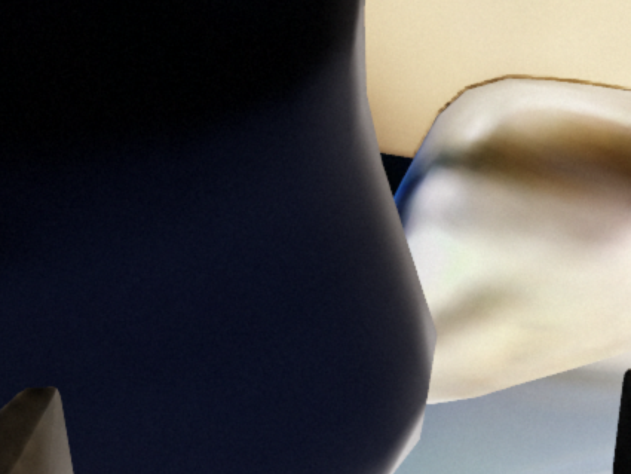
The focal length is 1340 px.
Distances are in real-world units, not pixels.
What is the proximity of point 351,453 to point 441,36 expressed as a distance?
6.3 cm

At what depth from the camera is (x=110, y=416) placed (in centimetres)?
16.2

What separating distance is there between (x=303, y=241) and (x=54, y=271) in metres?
0.032

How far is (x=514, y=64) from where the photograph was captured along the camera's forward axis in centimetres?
20.6

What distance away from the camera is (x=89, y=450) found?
0.167 m

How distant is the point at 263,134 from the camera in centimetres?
14.0

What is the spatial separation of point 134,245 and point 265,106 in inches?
0.81

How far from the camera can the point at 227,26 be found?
0.406 feet

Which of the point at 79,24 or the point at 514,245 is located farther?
the point at 514,245

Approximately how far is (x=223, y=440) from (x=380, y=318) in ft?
0.088

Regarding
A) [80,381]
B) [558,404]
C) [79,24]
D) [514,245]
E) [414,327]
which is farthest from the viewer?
[558,404]

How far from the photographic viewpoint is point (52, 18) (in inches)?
4.43

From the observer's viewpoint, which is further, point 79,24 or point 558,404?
point 558,404

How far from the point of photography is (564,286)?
23.1 cm

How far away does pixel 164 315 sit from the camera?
5.99 inches

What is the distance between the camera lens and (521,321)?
0.237 m

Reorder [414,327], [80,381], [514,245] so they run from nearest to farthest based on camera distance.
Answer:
[80,381]
[414,327]
[514,245]

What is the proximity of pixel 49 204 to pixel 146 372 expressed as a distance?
3.4 centimetres

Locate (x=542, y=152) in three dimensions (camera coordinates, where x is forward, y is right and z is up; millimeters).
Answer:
(212, 36, 13)

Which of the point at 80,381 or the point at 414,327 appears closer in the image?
the point at 80,381

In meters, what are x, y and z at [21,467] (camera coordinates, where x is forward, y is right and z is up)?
(0.101, -0.022, -0.017)

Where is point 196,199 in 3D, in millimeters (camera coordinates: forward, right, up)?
(140, -12, 4)
